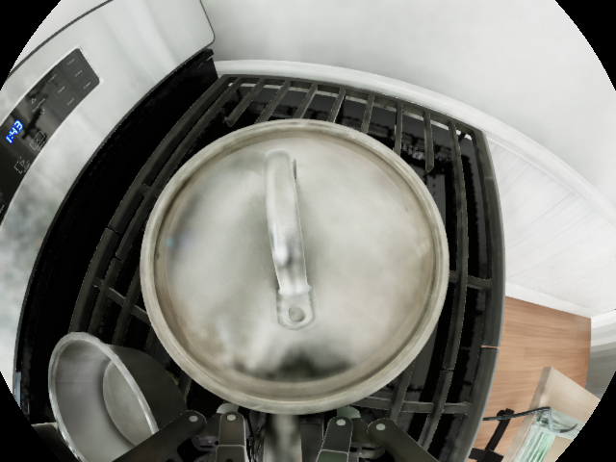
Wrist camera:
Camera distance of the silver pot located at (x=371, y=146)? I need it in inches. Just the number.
6.2
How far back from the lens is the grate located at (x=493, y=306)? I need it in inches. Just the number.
7.8
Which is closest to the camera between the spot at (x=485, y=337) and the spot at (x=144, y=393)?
spot at (x=144, y=393)
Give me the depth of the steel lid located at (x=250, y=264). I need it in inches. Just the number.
4.4
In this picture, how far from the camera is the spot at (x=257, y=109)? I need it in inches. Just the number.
15.6
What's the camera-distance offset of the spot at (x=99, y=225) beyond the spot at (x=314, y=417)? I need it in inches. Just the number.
1.6
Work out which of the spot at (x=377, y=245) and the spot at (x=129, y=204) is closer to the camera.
spot at (x=377, y=245)
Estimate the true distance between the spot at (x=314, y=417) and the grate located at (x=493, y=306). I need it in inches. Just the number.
9.6
